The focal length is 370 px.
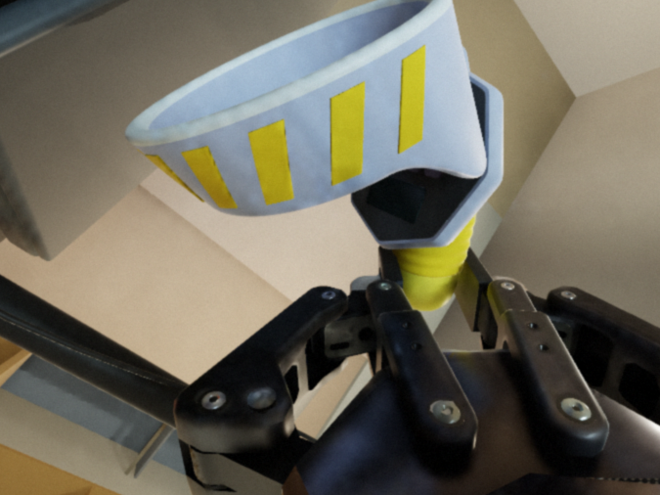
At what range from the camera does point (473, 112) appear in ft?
0.299

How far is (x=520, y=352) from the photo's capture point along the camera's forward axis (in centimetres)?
8.5

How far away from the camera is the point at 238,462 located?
7.8 cm

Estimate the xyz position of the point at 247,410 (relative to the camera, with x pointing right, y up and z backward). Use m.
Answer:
(-0.016, -0.033, -0.081)

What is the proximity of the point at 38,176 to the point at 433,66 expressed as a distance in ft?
0.554

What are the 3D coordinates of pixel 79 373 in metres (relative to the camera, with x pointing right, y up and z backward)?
(-0.154, -0.079, -0.264)

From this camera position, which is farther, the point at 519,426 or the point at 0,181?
the point at 0,181

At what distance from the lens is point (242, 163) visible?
7.4 centimetres

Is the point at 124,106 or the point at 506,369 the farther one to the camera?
the point at 124,106

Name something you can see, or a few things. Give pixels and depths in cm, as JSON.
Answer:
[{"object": "yellow handled ring", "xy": [342, 126], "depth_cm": 6.9}]

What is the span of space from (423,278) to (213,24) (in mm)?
158

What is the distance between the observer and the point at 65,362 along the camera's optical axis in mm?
261

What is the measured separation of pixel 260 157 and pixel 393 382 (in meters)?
0.058

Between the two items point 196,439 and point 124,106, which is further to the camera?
point 124,106

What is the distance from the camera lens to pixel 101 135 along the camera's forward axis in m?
0.188

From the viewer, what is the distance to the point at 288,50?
0.437ft

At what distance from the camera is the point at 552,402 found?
2.72 inches

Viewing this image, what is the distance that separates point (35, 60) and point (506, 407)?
14.5 cm
